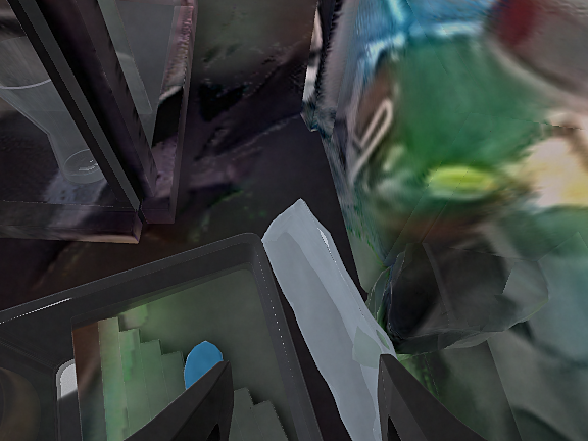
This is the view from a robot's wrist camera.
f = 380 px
distant one of the spot at pixel column 378, row 106, the spot at pixel column 446, row 35:
the spot at pixel column 378, row 106
depth separation the spot at pixel column 424, row 34 to the spot at pixel column 85, row 434:
1.4 inches
depth to the translucent box at column 12, row 366:
7.3 inches
the spot at pixel column 81, row 337 vs the spot at pixel column 426, row 61 farther:
the spot at pixel column 81, row 337
the spot at pixel column 371, row 108 distance from viewpoint:
7.5 inches
